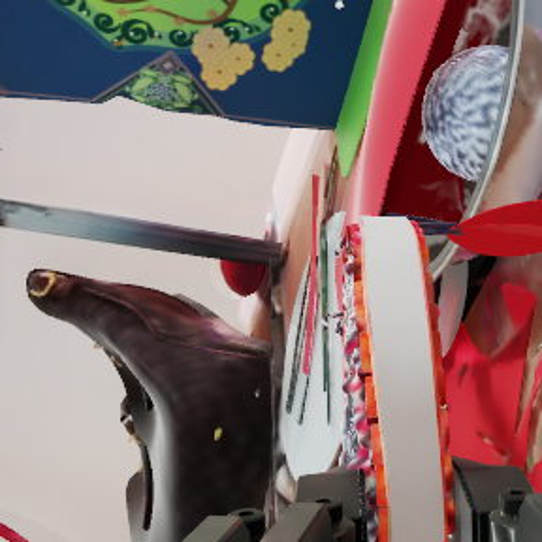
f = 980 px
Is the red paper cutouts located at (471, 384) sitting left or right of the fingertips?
right

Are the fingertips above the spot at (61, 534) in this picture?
yes

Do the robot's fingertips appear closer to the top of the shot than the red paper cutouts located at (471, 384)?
no

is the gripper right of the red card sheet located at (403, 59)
no

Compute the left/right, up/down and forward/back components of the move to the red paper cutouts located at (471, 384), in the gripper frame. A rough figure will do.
right: 4 cm, down: 3 cm, forward: 22 cm

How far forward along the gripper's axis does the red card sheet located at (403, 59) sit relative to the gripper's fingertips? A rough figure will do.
23 cm

